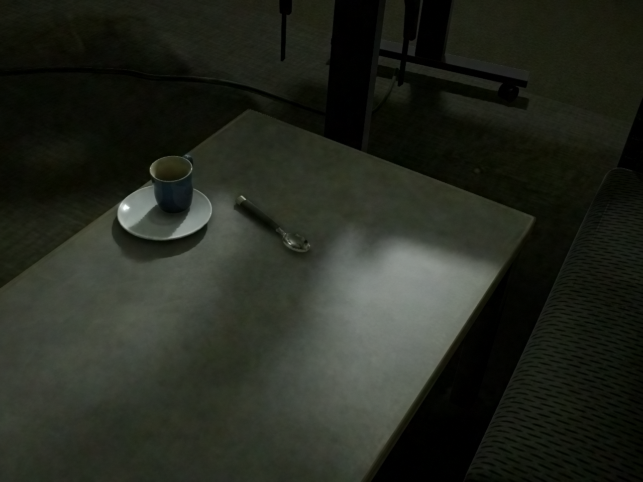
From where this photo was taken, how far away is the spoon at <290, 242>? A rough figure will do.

The spoon at <290, 242> is at a depth of 4 ft.

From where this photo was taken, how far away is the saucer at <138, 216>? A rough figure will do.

The saucer at <138, 216> is at a depth of 4 ft.

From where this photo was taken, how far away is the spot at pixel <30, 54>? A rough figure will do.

The spot at pixel <30, 54> is at a depth of 8 ft.

